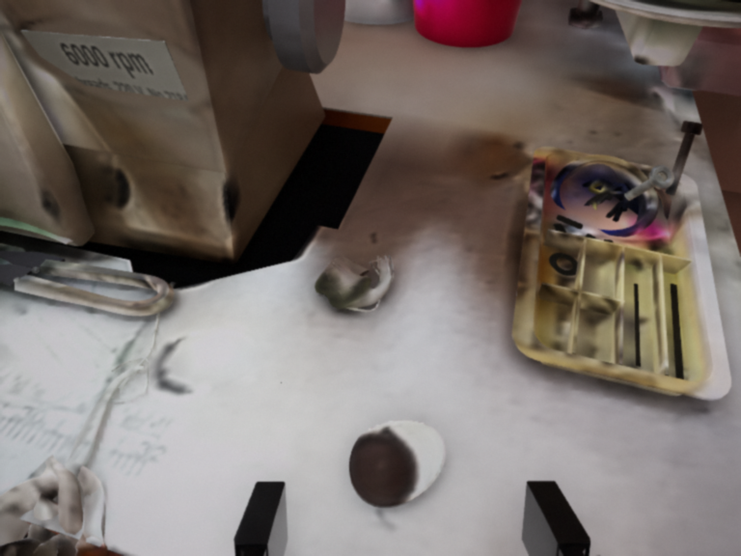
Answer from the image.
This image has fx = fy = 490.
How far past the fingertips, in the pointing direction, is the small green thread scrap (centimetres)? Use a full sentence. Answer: In the gripper's forward direction, the gap from the tips to the small green thread scrap measures 10.6cm.
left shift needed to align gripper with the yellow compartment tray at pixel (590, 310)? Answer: No.
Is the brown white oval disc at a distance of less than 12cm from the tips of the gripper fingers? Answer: Yes.
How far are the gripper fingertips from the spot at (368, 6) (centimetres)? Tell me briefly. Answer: Straight-line range from the fingertips to the spot at (368, 6): 42.5cm.
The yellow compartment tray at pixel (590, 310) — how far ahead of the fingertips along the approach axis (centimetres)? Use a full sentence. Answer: Along the tool axis, the yellow compartment tray at pixel (590, 310) sits beyond the tool tip by 10.1cm.
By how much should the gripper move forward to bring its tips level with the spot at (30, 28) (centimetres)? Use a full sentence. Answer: In the pointing direction, the distance still to close between the jaws and the spot at (30, 28) is 9.8cm.
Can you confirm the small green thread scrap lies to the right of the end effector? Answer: No.
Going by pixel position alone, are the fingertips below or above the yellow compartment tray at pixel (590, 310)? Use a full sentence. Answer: The fingertips appear below the yellow compartment tray at pixel (590, 310) in the photo.
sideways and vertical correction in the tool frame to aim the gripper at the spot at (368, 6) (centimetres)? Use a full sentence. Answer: Aligning the claw with the spot at (368, 6) in the gripper's own frame takes 1.1cm left and 21.4cm up.
